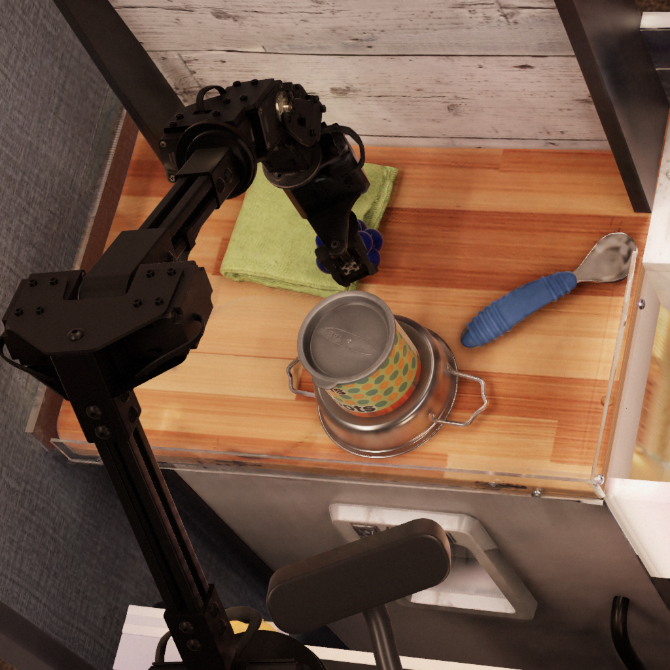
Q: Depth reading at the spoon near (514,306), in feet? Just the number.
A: 5.3
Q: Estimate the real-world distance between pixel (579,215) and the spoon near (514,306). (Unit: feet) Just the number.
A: 0.3
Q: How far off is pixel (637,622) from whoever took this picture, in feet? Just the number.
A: 6.0
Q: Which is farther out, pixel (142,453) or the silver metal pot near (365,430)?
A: silver metal pot near (365,430)
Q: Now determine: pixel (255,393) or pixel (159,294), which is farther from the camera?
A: pixel (255,393)
